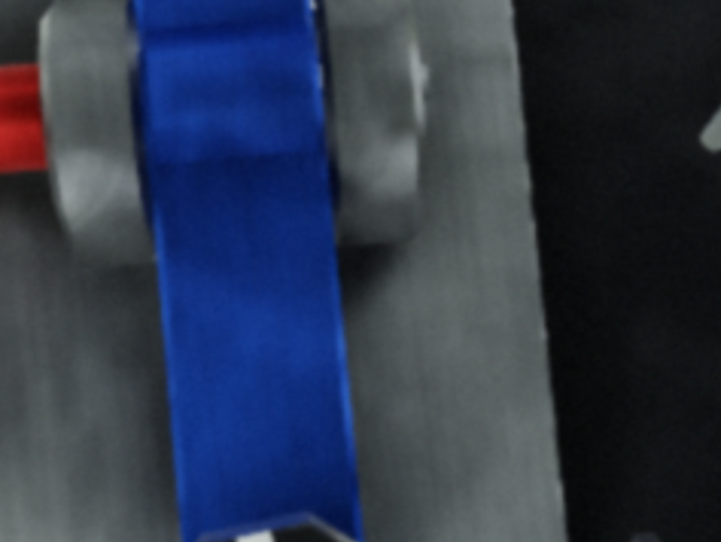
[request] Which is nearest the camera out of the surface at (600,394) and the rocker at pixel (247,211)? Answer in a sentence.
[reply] When the surface at (600,394) and the rocker at pixel (247,211) are compared by distance to the camera, the closer is the rocker at pixel (247,211).
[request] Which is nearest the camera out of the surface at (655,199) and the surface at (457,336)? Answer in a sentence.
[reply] When the surface at (655,199) and the surface at (457,336) are compared by distance to the camera, the closer is the surface at (457,336).
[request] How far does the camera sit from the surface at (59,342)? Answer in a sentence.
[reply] By my estimate, the surface at (59,342) is 188 mm from the camera.
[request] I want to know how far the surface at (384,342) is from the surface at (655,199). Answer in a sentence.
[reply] Measured point to point, the surface at (384,342) and the surface at (655,199) are 51 mm apart.
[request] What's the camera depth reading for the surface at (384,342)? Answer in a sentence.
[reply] The camera depth at the surface at (384,342) is 190 mm.
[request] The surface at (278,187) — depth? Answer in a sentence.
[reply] From where the picture was taken, the surface at (278,187) is about 173 mm away.
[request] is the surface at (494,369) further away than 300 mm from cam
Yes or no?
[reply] no
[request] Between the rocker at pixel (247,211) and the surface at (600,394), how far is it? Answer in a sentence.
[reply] The surface at (600,394) and the rocker at pixel (247,211) are 67 mm apart.
